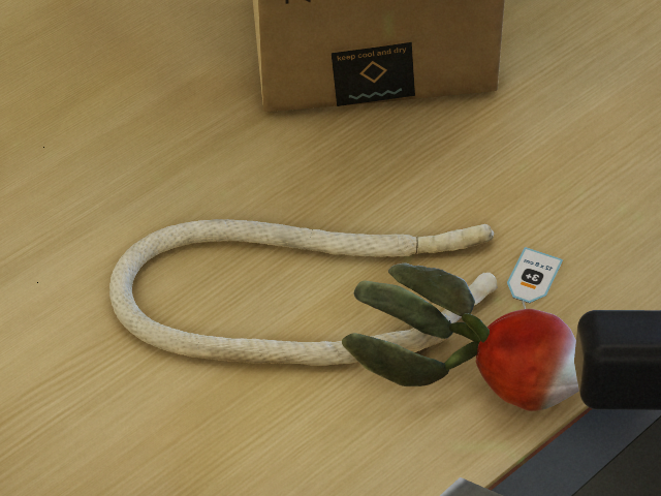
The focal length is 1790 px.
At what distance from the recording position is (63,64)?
5.280ft

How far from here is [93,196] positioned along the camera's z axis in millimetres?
1498

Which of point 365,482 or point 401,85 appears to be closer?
point 365,482

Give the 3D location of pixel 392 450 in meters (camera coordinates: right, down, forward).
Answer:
(0.046, 0.149, 1.319)

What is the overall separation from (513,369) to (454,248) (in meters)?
0.18

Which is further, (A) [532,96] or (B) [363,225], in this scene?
(A) [532,96]

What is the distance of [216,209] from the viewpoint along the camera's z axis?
148.6 cm

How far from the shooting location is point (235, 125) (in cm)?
155.2

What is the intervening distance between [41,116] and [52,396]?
31.0cm

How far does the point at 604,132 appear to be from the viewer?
60.50 inches

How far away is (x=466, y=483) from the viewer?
1.26 metres

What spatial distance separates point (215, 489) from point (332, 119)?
0.39 metres

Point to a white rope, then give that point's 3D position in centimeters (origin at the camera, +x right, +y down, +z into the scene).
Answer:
[131,260], at (-15.9, 1.0, 142.8)

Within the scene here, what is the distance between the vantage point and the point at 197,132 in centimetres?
154.7

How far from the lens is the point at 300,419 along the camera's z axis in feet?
4.39

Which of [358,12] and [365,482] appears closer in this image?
[365,482]

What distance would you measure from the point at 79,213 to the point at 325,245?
0.21 metres

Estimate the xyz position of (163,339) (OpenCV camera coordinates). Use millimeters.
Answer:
(-128, 70, 1375)
